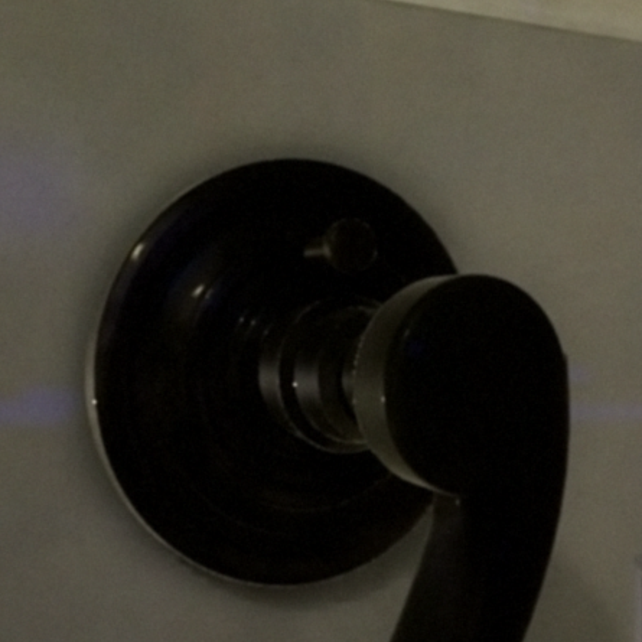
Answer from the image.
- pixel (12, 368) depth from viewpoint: 5.3 inches
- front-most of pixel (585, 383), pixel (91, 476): Pixel (91, 476)
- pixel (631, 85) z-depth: 7.2 inches
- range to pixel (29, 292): 5.4 inches
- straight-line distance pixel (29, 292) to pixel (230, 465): 1.5 inches
